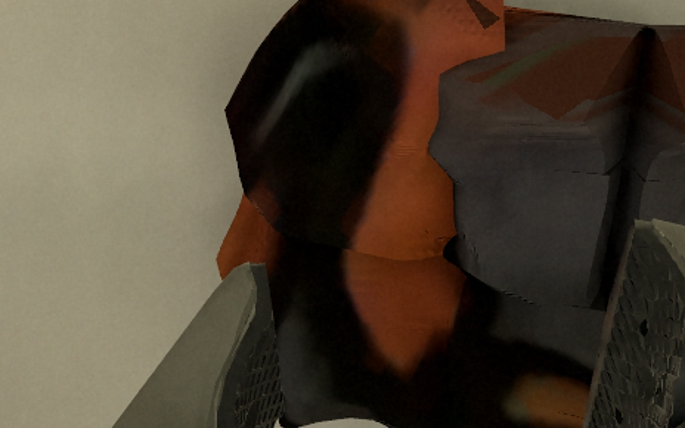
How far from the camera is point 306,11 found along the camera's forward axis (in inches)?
6.26

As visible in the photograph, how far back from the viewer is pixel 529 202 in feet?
0.522

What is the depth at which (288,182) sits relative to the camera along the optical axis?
0.581ft

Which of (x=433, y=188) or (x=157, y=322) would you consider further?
(x=157, y=322)

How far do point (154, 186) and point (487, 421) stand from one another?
127mm

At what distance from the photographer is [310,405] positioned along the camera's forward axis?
203 mm

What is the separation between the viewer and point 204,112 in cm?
24.4

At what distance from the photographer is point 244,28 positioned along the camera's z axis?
0.235 m

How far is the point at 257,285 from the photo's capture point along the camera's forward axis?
119 millimetres

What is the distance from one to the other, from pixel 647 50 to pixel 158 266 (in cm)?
16.6

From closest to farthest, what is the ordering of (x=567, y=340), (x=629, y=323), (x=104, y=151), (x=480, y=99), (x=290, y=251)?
1. (x=629, y=323)
2. (x=480, y=99)
3. (x=567, y=340)
4. (x=290, y=251)
5. (x=104, y=151)

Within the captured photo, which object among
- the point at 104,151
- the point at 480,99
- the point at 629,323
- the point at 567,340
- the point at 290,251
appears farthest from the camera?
the point at 104,151

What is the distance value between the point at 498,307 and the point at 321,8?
76 mm

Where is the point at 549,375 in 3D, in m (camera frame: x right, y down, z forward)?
(0.048, 0.038, 0.182)

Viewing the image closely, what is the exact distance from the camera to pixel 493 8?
0.157 metres

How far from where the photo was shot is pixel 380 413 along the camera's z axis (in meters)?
0.207

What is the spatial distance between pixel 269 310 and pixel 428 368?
88 millimetres

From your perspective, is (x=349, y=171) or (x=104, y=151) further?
(x=104, y=151)

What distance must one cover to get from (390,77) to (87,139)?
134 millimetres

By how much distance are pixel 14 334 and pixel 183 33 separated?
11.9cm

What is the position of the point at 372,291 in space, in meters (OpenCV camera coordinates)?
(0.007, 0.018, 0.187)

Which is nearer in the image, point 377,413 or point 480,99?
point 480,99

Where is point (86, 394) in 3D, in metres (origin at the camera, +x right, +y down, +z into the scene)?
(-0.088, 0.062, 0.279)
